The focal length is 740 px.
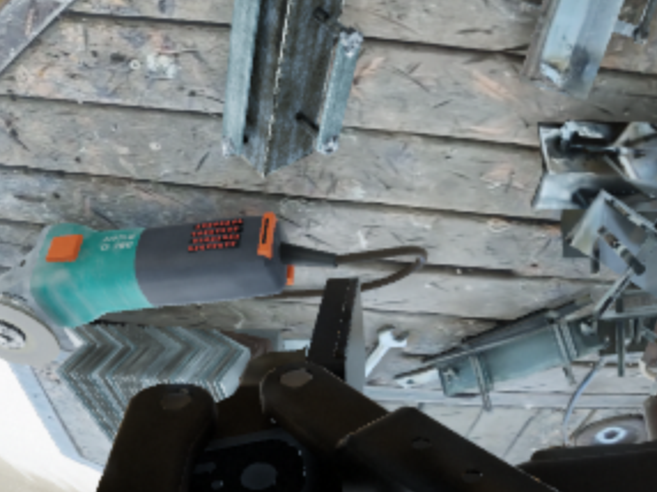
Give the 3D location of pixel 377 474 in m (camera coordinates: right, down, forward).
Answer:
(0.006, 0.029, 0.089)

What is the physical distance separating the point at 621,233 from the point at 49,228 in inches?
18.40

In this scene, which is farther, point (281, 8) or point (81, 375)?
point (81, 375)

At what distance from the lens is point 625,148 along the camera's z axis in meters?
0.487

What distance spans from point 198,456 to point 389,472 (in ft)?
0.103

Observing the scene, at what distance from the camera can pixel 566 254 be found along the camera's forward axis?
1.764 ft

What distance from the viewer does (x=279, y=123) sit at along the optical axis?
479 mm

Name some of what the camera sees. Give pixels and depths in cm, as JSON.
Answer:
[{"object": "green angle grinder", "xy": [104, 265], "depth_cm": 57.1}]

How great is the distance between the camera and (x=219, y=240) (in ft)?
1.817

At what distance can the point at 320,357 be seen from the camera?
0.409ft

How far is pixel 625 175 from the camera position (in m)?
0.476

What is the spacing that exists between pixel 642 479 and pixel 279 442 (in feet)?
0.175

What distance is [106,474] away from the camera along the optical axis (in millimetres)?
94

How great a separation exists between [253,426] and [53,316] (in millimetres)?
532

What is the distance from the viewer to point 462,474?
8.3 centimetres

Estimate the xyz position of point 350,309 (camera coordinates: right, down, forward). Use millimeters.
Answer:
(4, 12, 140)
